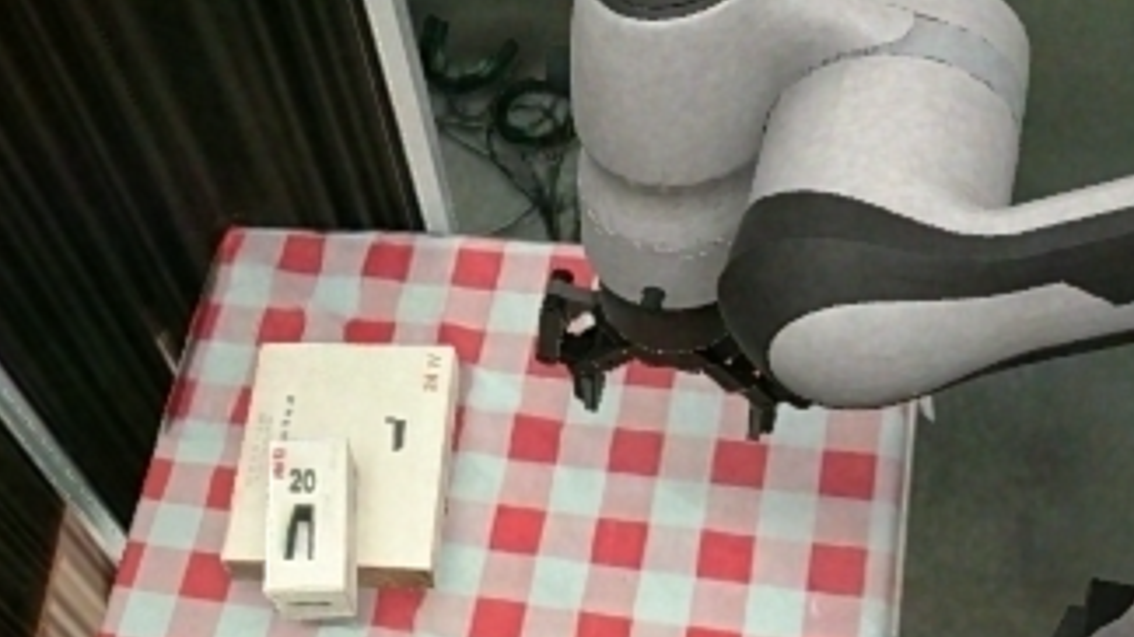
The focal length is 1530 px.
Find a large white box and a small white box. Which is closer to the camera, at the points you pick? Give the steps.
Large white box: at (344, 400), depth: about 123.2 cm
Small white box: at (309, 593), depth: about 110.7 cm
Depths: 110.7 < 123.2
Closer: small white box
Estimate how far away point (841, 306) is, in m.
0.544
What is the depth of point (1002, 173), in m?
0.569
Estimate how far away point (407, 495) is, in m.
1.184
